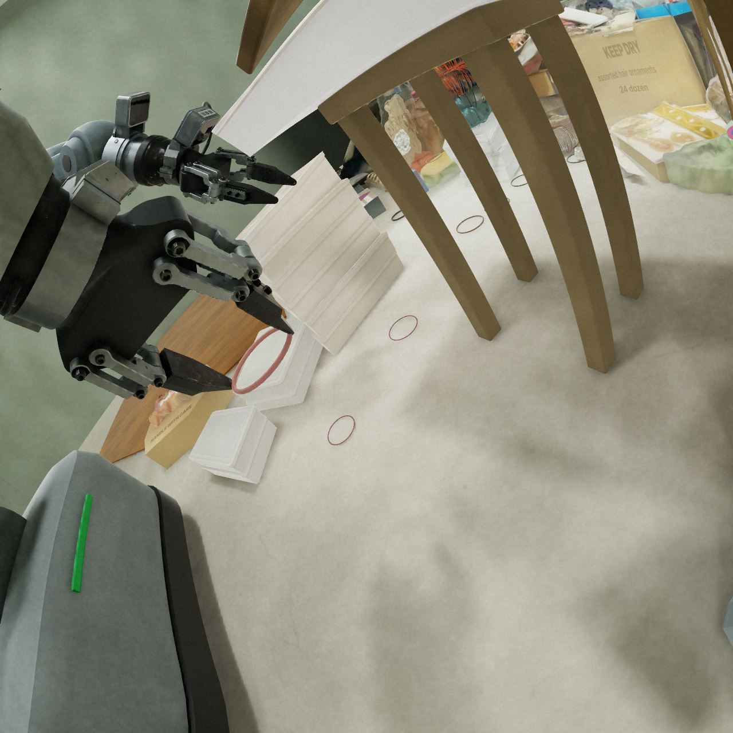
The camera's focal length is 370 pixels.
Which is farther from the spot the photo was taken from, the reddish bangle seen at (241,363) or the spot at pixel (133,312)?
reddish bangle seen at (241,363)
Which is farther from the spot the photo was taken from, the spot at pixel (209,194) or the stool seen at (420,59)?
spot at pixel (209,194)
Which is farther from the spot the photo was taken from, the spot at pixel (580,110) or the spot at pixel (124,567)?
spot at pixel (124,567)
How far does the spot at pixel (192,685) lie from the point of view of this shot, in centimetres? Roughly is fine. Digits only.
24
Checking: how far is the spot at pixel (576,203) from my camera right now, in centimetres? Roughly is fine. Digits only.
21
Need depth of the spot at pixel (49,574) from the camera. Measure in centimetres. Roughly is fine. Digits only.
22
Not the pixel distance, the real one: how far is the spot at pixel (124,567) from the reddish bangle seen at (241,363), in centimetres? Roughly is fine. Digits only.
30
